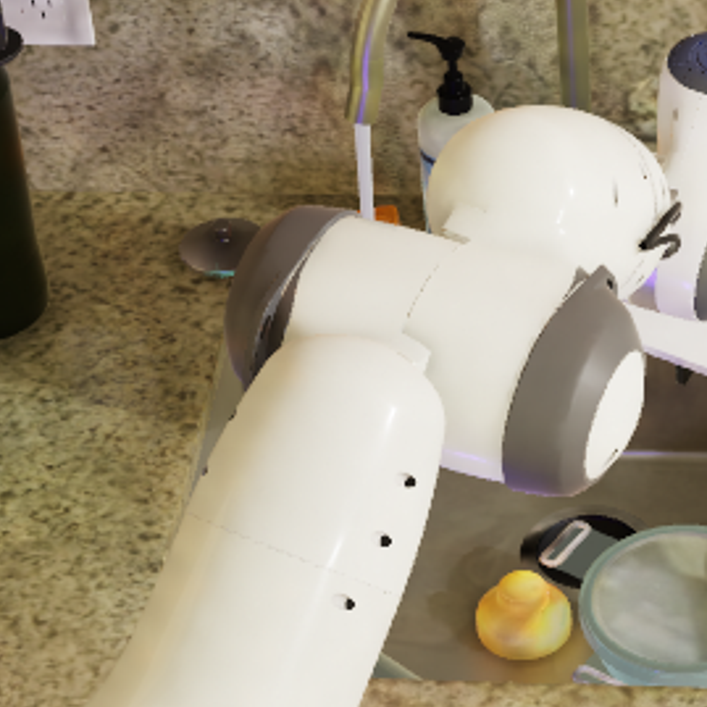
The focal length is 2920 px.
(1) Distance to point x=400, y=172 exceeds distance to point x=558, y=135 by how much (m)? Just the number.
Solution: 0.79
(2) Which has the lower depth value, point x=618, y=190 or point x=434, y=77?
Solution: point x=618, y=190
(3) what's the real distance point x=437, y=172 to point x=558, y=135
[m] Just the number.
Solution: 0.07
